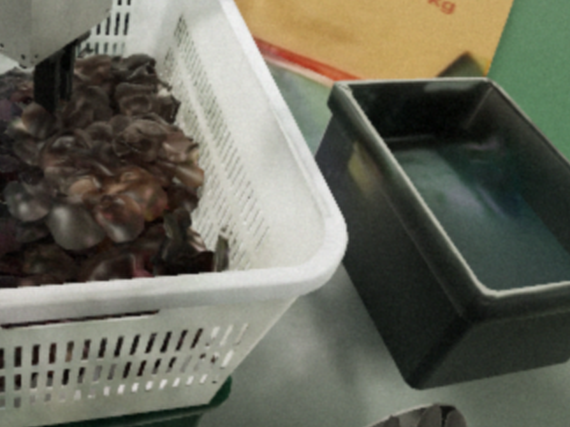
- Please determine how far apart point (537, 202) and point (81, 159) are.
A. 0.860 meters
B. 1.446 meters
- A
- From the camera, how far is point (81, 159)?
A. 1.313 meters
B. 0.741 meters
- B
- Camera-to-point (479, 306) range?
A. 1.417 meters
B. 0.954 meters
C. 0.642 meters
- B
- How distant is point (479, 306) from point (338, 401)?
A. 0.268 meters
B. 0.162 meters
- A
